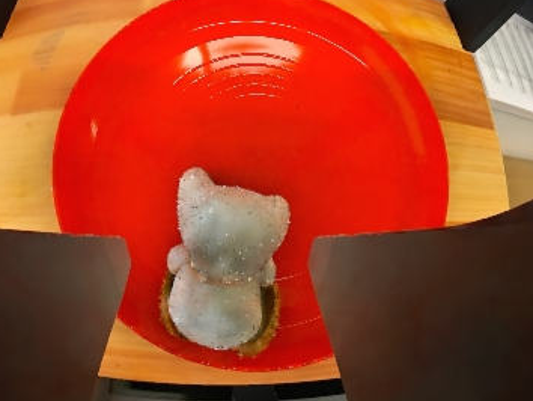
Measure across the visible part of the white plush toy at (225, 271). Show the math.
Physical span ≈ 5.6 cm
Endpoints: (212, 348), (240, 187)
Apparent span = √((240 - 212)² + (348 - 187)²) = 163 px
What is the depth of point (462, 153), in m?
0.149
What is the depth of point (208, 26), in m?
0.153
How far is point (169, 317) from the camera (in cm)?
12.0
